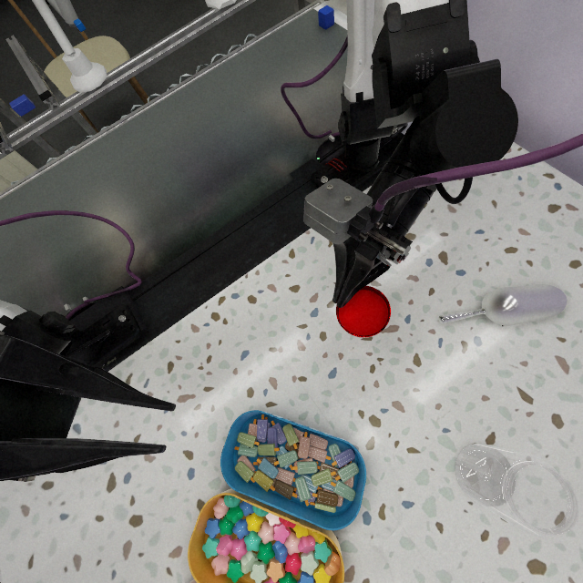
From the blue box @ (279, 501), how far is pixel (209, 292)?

Roughly 0.340 m.

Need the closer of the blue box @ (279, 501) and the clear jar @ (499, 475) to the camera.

The clear jar.

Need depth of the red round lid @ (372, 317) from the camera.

Roughly 0.383 m.

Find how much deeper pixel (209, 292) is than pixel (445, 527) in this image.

Roughly 0.166 m.

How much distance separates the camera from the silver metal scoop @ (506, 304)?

Roughly 0.443 m.

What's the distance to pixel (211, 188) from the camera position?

Roughly 0.642 m.

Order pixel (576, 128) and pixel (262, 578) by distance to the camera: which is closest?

Pixel (262, 578).

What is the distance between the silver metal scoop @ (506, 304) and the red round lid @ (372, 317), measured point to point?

Roughly 0.218 m.

